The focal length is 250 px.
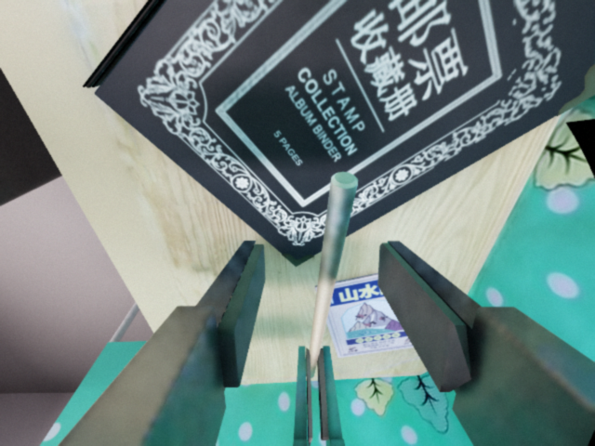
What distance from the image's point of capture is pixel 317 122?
0.683 ft

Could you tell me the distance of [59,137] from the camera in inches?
9.75

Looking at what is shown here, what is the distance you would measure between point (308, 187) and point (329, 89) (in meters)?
0.087

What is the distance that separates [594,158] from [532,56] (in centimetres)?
27.3

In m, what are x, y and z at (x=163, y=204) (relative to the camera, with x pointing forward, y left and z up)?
(0.291, 0.158, 0.021)

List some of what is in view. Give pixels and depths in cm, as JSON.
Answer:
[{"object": "wooden chopstick", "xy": [339, 202], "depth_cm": 5.8}]

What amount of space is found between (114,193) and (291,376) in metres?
0.472

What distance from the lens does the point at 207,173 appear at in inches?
9.03

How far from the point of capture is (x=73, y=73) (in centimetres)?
21.8

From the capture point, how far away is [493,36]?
0.180 meters

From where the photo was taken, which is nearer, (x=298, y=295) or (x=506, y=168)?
(x=506, y=168)

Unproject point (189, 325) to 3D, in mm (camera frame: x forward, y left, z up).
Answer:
(38, 17, -16)

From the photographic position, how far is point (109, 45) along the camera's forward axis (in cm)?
20.8

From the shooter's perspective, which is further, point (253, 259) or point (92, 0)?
point (92, 0)

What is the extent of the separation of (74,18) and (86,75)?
4.1 centimetres

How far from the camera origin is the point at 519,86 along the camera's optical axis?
202 mm

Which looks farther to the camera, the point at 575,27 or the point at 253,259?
the point at 575,27

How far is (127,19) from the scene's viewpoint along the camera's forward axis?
7.80 inches
